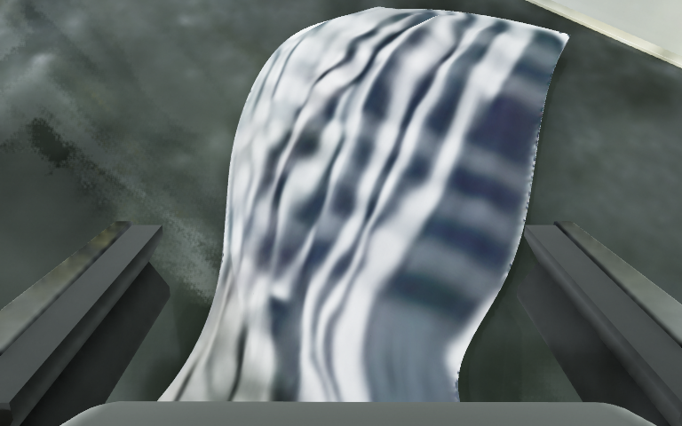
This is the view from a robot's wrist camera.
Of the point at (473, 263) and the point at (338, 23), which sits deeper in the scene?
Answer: The point at (338, 23).
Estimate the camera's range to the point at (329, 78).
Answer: 18.1 cm.
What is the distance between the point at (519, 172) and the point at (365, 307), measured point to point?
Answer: 6.2 cm.
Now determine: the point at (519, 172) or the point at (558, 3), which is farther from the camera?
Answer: The point at (558, 3).
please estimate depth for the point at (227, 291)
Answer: 15.9 cm.
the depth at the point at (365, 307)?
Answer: 14.1 cm.
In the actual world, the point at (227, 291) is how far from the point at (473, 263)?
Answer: 7.0 cm.
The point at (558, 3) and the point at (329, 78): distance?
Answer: 10.2 cm.
